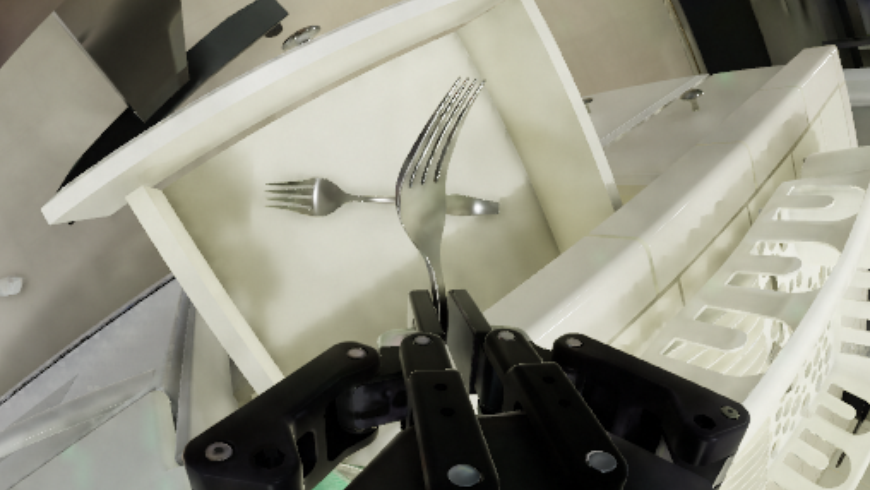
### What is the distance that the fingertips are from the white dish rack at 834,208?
36.7 cm

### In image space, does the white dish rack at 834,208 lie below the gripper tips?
no

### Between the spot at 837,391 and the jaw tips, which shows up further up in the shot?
the jaw tips

